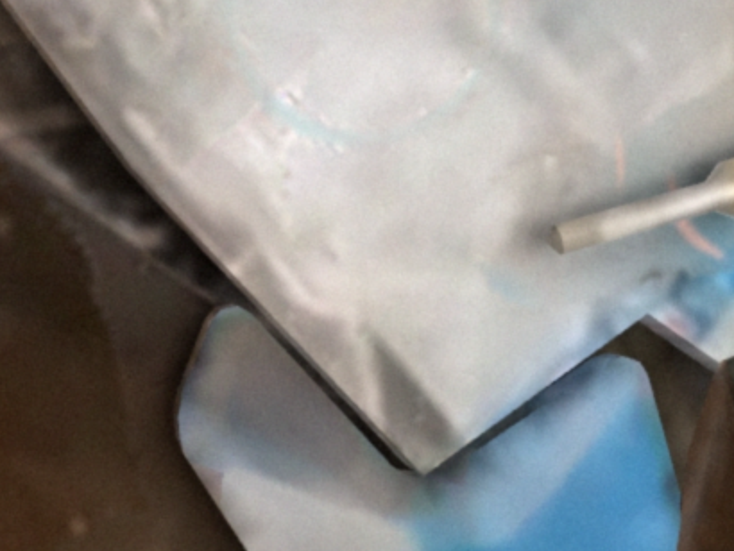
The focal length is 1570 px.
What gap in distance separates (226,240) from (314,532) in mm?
55

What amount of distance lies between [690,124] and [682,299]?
33 millimetres

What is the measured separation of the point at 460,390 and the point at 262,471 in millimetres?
40

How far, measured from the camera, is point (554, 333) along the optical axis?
296mm

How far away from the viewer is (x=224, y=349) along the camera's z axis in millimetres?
282

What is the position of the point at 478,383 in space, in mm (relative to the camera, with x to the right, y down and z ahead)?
(21, 20, 293)

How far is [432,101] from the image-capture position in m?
0.289

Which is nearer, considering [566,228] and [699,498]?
[699,498]

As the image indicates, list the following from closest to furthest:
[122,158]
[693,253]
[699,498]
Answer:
[699,498] < [122,158] < [693,253]

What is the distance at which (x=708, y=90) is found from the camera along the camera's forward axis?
0.302m

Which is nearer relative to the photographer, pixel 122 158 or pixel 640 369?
pixel 122 158

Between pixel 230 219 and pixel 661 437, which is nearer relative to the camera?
pixel 230 219

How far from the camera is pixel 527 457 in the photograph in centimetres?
29.6

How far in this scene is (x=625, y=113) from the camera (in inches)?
11.74

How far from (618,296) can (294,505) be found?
7.2 centimetres

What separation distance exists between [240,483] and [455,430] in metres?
0.041

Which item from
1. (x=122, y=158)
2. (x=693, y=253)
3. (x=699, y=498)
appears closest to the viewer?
(x=699, y=498)

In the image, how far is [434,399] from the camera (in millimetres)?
291

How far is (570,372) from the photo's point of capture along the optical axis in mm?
309

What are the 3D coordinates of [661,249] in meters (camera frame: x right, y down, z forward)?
(0.055, -0.005, 0.301)

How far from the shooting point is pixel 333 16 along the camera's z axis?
0.284m

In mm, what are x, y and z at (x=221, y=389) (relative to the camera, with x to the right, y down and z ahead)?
(-26, 20, 281)
